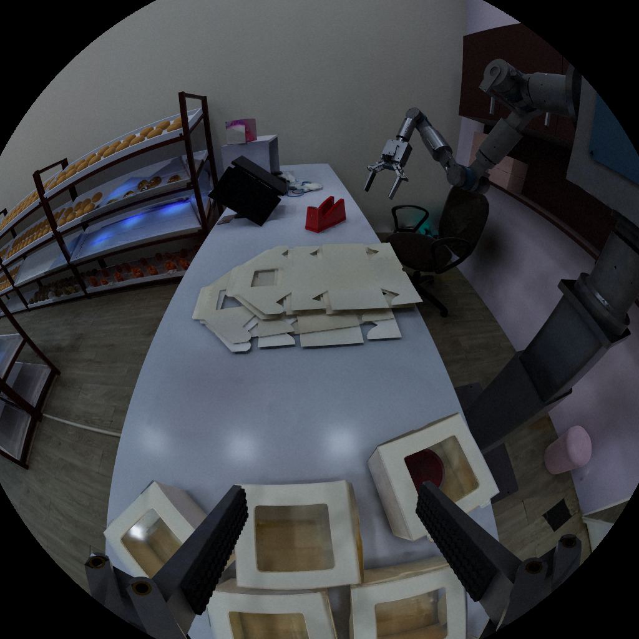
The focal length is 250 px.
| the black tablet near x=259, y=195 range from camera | 87.1 centimetres |
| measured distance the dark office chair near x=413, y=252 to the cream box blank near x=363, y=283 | 106.7 centimetres |
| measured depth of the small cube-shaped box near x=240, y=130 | 88.8 centimetres |
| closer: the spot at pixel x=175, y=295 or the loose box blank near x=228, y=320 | the loose box blank near x=228, y=320 |
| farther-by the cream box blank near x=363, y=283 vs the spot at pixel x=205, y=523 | 52.4 centimetres |
